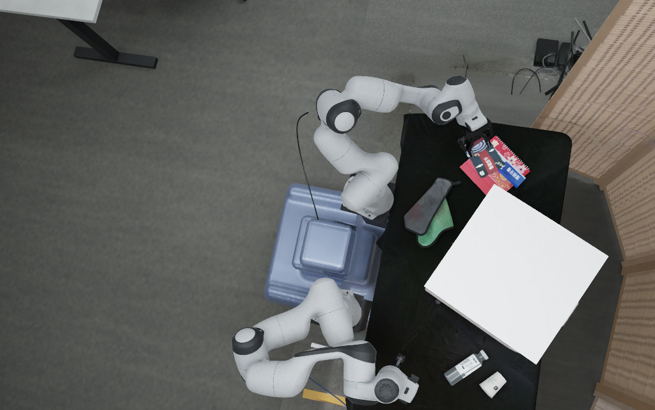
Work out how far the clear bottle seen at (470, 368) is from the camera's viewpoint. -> It's 2.12 m away.
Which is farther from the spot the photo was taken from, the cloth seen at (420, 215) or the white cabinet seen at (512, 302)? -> It would be the cloth.
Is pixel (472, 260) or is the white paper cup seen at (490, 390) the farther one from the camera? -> The white paper cup seen at (490, 390), I'd say.
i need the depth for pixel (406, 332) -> About 2.24 m from the camera.
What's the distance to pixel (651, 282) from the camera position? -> It's roughly 2.41 m from the lens.
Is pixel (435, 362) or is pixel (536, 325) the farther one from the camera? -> It's pixel (435, 362).
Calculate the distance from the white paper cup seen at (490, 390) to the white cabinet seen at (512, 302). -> They're about 0.60 m apart.
